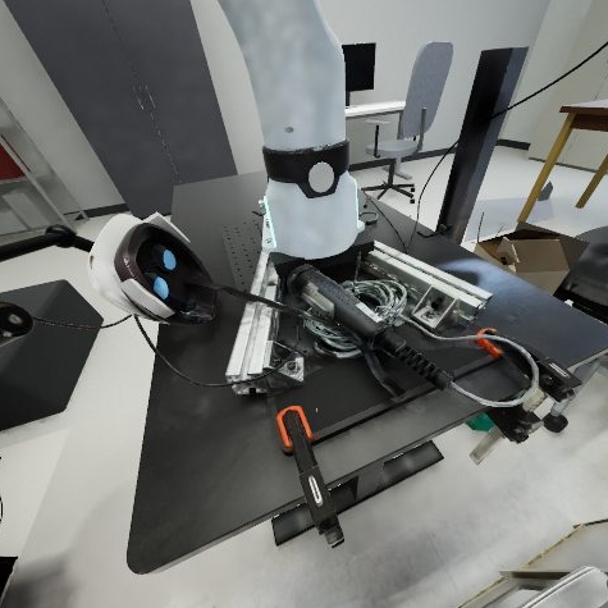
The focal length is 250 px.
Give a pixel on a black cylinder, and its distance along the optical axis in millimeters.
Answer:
[365, 325], 287 millimeters

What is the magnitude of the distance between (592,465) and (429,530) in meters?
0.607

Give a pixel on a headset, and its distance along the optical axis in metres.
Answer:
[141, 279], 0.302 metres

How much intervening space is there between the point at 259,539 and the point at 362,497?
339 mm

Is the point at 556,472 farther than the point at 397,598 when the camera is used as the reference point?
Yes

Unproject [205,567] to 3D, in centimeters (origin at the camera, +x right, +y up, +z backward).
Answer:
(-27.4, -77.2, -66.3)

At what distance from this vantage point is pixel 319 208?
35.9cm

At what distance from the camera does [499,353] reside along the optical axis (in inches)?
10.43

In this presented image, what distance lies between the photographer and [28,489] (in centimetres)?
92.2

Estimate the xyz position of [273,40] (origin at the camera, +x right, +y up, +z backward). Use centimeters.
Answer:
(-2.3, 24.5, -26.4)

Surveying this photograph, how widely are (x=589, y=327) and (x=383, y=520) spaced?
75.4 centimetres

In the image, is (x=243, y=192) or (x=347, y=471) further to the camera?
(x=243, y=192)

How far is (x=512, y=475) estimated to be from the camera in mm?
694

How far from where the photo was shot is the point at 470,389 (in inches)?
10.11

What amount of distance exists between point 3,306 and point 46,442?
4.192ft

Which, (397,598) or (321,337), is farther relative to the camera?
(397,598)

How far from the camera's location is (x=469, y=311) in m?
0.298

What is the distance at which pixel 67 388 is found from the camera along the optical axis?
3.965 ft

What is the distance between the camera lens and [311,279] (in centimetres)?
35.2
